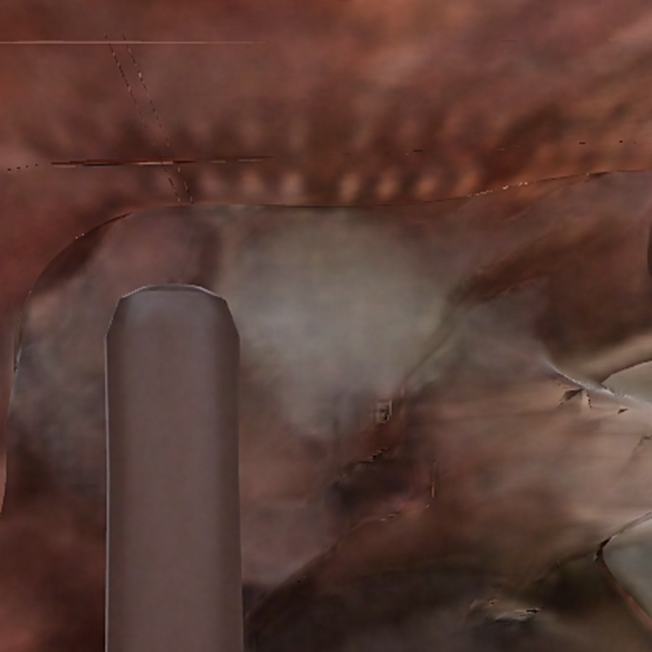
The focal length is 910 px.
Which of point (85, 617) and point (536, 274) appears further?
point (536, 274)

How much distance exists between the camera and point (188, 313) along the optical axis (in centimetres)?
13.5

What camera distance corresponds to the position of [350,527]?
16.8 centimetres

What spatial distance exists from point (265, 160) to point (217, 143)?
0.011 metres

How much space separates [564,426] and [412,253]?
68 millimetres

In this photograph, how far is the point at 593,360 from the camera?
17.2 cm

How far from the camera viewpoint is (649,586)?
0.503 ft

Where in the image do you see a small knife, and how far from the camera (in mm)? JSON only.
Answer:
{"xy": [197, 400], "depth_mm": 132}

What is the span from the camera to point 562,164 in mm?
184

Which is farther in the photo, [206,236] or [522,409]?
[206,236]

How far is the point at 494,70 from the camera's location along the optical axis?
0.145 m

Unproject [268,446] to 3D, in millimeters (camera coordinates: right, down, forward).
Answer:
(-11, 23, 172)

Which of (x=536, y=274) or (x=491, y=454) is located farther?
(x=536, y=274)

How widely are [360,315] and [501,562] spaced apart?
0.184ft

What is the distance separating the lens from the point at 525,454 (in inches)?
5.92

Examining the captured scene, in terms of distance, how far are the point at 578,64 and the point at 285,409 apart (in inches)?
3.11

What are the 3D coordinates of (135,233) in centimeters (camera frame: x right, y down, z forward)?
(-3.8, -1.8, 18.1)

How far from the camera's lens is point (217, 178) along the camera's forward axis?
0.178 metres
